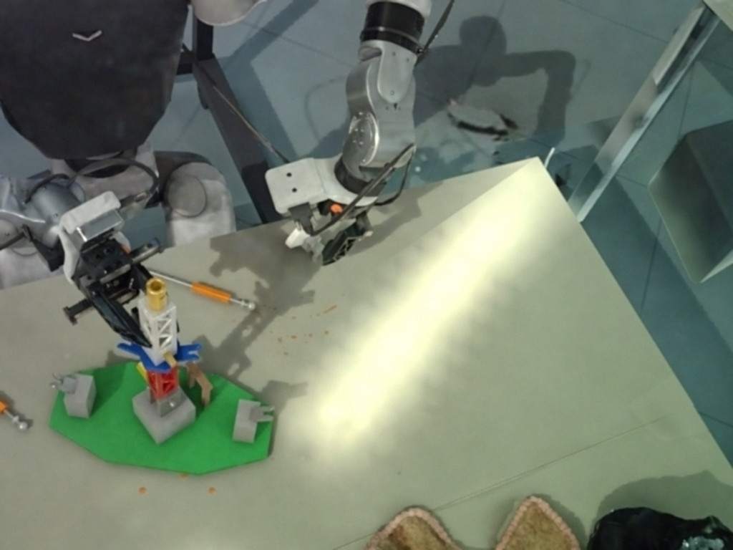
| farther of the point at (71, 427) and the point at (310, 265) | The point at (310, 265) |
| farther of the point at (325, 267) and the point at (198, 491) | The point at (325, 267) |
| farther of the orange handled metal rod at (202, 289) and the point at (359, 67) | The orange handled metal rod at (202, 289) |
| the point at (56, 279) z distance from camera | 99 cm |
| the point at (168, 13) camera distance | 87 cm |
| spatial distance the orange handled metal rod at (202, 289) to the point at (71, 427) | 21 cm |
| the point at (359, 67) → the point at (310, 265) length | 29 cm |
